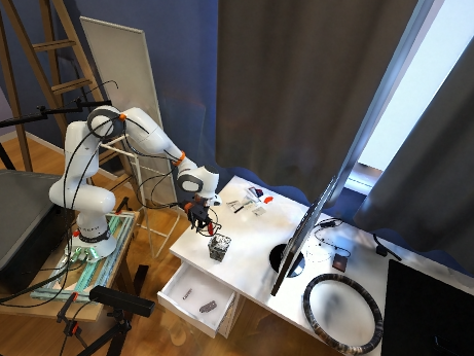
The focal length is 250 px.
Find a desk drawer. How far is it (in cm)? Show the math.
Location: (217, 290)
Endpoints: (168, 281), (226, 315)
Size in the image = sqrt((226 - 168)^2 + (315 - 281)^2) = 67 px
True size: about 32.5 cm
Depth = focal length * true size / size in the image = 250 * 32.5 / 67 = 121.3 cm
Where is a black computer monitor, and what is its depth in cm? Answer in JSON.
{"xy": [285, 264], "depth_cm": 93.1}
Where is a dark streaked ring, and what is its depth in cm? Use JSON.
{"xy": [355, 285], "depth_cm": 125.0}
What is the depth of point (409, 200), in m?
1.289
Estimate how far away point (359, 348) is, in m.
1.031
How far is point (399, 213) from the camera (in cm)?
135.6
